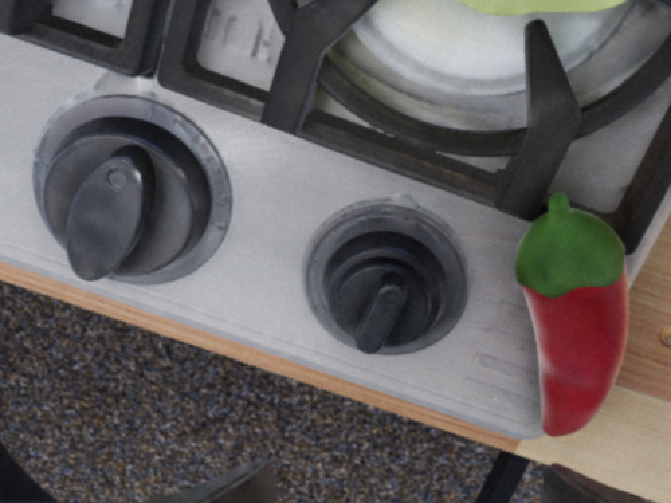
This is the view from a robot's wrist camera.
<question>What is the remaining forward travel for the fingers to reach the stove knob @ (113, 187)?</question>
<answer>Something like 6.6cm.</answer>
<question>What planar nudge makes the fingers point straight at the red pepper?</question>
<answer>Move 3.8cm to the right and 1.0cm up.</answer>
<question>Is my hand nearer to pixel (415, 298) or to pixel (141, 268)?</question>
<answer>Pixel (415, 298).</answer>
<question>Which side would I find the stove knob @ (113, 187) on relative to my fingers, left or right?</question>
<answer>Left!</answer>
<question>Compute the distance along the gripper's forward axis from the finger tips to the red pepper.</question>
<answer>Approx. 4.4cm.</answer>
